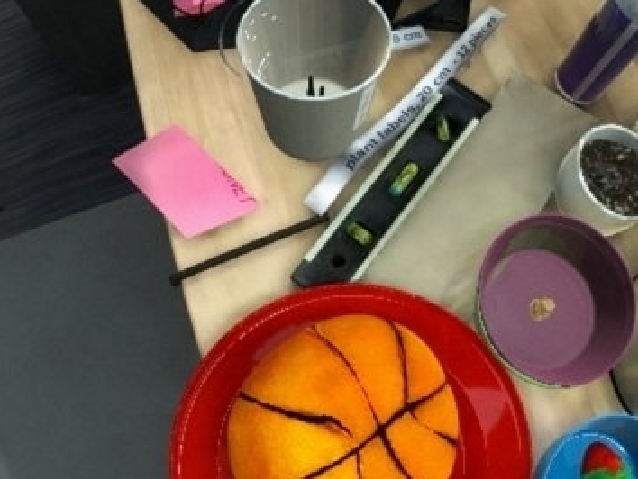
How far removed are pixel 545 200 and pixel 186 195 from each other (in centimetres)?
28.2

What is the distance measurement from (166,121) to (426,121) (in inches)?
8.34

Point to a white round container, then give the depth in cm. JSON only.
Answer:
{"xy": [572, 184], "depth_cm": 42.2}

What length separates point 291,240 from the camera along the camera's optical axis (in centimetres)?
44.8

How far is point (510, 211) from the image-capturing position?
0.444 m

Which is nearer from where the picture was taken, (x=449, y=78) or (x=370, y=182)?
(x=370, y=182)

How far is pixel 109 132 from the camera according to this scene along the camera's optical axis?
61.87 inches

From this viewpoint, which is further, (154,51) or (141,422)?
(141,422)

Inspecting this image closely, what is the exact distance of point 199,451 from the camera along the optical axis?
387mm

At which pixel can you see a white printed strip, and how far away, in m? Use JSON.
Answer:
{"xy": [478, 29], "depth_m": 0.491}

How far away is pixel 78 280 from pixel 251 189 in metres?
1.156

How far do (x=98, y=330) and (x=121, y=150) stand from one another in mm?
495

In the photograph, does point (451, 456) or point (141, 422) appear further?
point (141, 422)

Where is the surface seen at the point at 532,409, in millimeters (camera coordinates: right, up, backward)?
(163, -127, -414)

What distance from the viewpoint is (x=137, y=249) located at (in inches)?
58.01

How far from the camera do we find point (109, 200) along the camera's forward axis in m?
1.513

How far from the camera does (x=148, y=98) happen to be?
482 millimetres

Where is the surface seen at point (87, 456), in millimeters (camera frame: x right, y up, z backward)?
(-587, -528, -1323)

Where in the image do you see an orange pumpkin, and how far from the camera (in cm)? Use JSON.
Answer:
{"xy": [314, 433], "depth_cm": 30.2}

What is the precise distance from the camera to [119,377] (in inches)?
54.34
